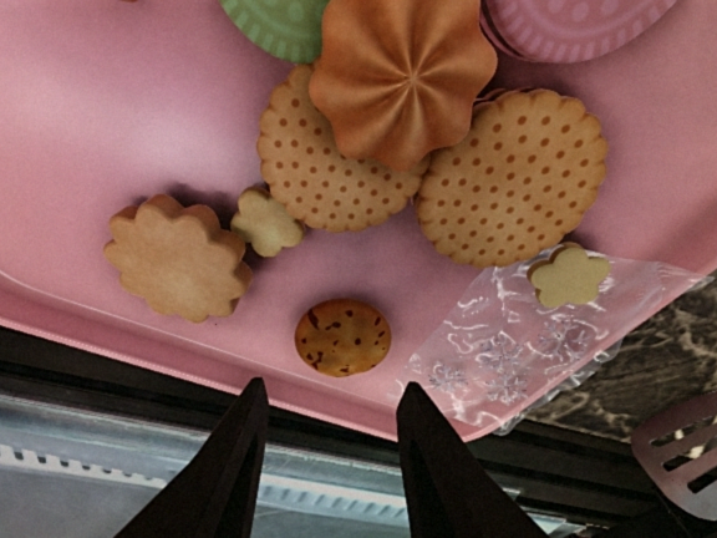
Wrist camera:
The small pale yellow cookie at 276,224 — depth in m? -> 0.092
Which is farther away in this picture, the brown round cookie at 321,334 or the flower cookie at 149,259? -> brown round cookie
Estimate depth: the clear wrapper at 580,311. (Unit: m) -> 0.113
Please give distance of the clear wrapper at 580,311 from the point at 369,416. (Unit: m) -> 0.090
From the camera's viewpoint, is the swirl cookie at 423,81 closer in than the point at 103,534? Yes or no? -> yes
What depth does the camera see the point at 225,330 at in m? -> 0.120
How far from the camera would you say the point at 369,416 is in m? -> 0.145
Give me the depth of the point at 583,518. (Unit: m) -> 0.239
